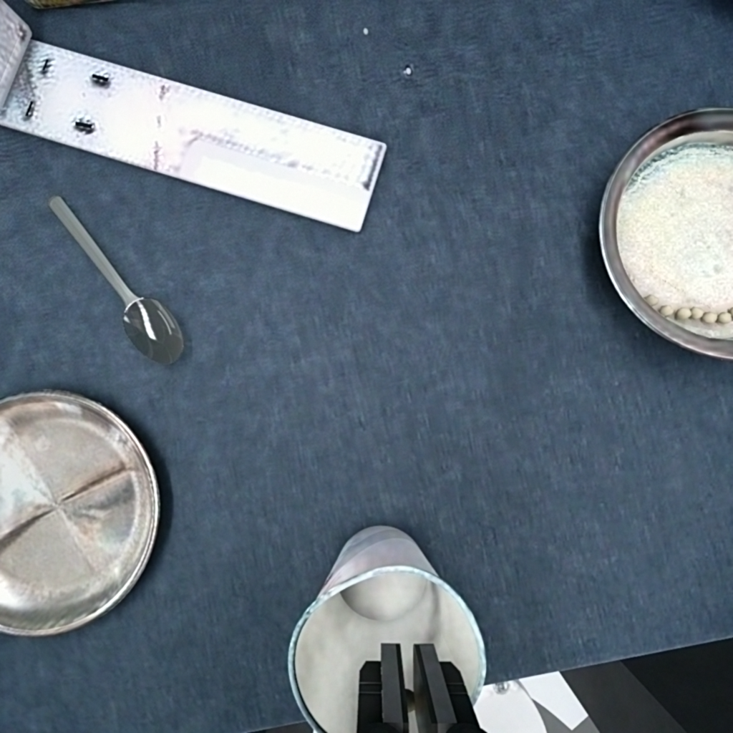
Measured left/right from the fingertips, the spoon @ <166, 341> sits 13.7 centimeters to the left.
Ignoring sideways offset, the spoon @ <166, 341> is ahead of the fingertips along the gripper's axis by 11.2 centimeters.
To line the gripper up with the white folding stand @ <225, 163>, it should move 10.2 centimeters to the left and 23.8 centimeters up.
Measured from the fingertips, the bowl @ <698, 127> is 30.0 centimeters away.
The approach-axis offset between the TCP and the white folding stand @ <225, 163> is 10.9 centimeters.
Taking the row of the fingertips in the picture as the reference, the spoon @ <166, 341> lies above it.
